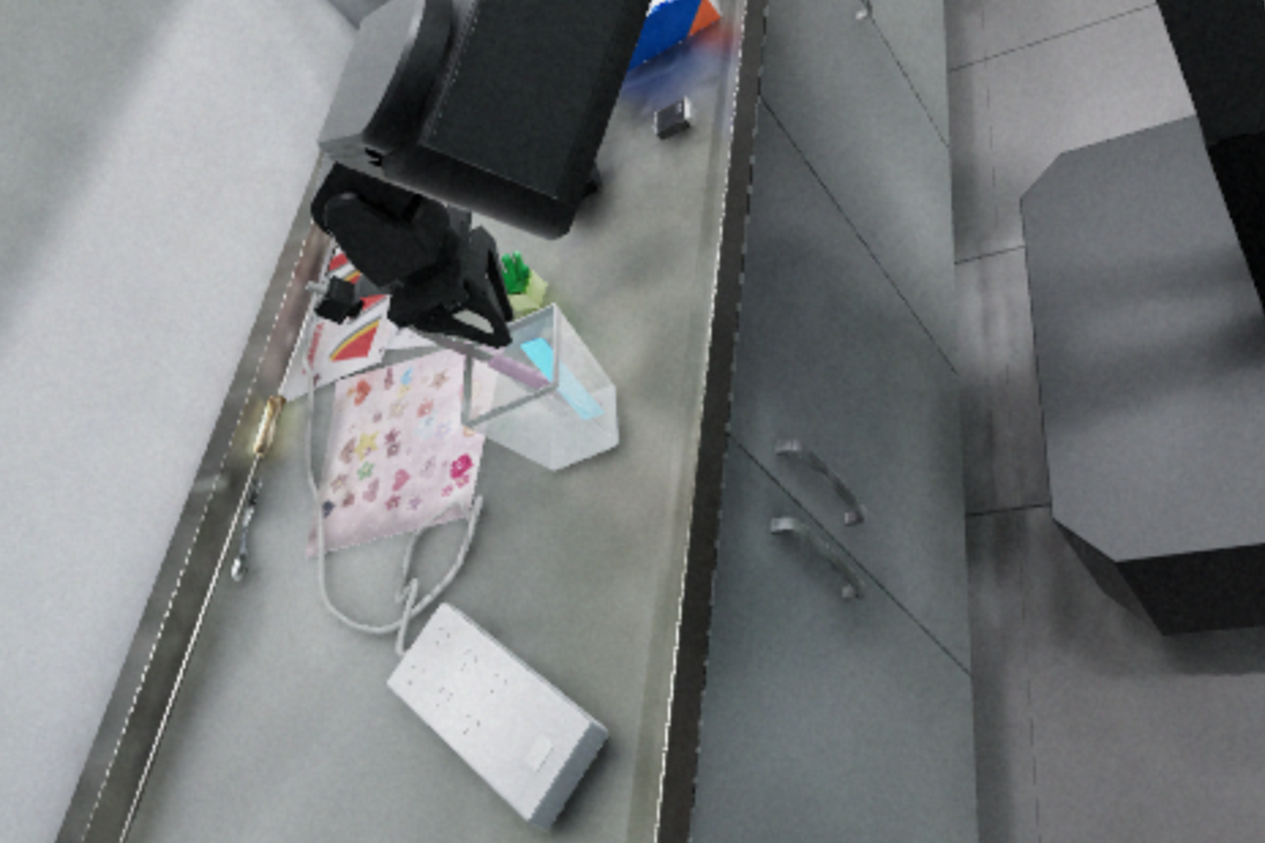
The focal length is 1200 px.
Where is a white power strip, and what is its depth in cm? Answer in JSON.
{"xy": [538, 778], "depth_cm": 83.9}
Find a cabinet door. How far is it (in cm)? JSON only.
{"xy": [892, 148], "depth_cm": 168.6}
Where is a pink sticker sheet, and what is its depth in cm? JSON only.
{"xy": [407, 418], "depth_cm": 119.8}
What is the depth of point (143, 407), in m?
1.244
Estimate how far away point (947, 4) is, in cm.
235.4
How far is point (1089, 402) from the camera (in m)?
1.420
